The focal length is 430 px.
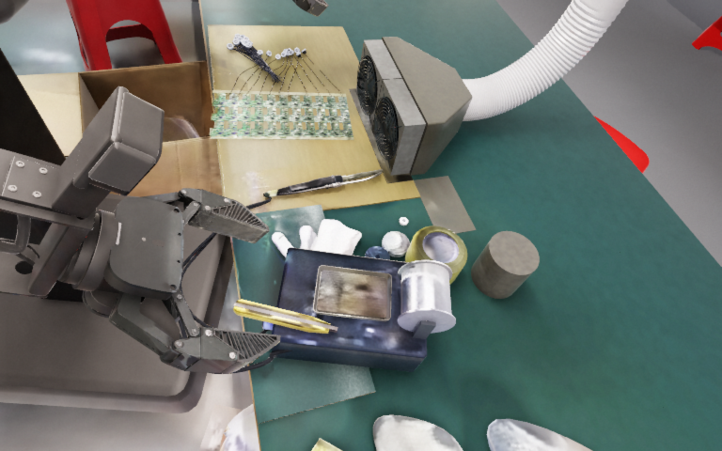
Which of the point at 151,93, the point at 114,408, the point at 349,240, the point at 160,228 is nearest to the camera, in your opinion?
the point at 160,228

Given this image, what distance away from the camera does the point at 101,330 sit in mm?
1035

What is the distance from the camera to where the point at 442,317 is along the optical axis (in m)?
0.505

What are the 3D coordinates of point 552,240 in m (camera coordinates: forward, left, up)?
(0.771, -0.346, -0.026)

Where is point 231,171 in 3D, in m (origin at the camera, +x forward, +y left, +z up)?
(0.754, 0.229, 0.096)

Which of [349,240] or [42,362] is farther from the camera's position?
[42,362]

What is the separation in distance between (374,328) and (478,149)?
0.502 metres

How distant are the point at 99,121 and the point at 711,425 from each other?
824 mm

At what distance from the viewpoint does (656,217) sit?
843mm

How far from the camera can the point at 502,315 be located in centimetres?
66.8

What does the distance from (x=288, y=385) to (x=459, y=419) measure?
23.2cm

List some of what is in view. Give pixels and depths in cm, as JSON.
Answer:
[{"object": "green circuit board panel", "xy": [317, 105], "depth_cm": 88.6}, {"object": "fume extractor", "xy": [410, 121], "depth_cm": 71.0}, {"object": "grey cylinder", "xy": [504, 268], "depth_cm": 62.3}]

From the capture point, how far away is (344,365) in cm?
58.4

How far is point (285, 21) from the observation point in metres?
1.061

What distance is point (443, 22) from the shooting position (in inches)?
46.00

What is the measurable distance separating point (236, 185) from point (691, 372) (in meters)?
0.787

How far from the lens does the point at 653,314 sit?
2.326 feet

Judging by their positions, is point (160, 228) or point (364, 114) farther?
point (364, 114)
